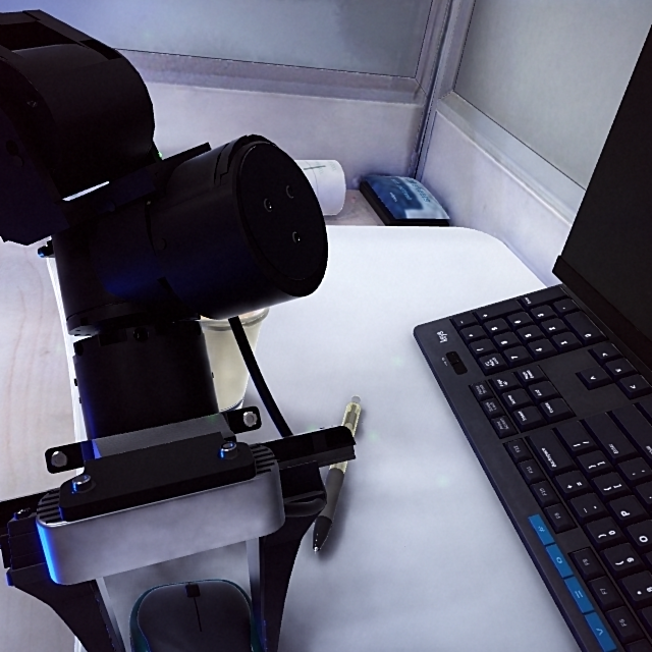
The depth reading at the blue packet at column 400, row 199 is 907 mm.
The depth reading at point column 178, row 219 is 268 mm.
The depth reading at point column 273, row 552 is 309 mm.
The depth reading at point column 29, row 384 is 565 mm.
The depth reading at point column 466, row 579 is 402 mm.
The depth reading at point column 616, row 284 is 500 mm.
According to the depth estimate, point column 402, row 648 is 360 mm from the camera.
